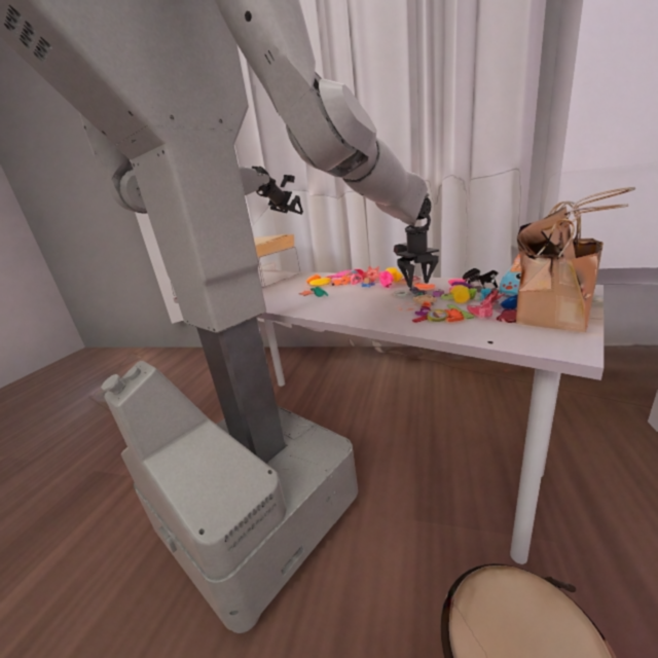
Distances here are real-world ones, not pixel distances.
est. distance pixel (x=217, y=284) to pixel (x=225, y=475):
437 mm
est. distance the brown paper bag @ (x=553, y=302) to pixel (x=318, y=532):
825 mm
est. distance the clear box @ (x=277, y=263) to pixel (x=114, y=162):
651 mm
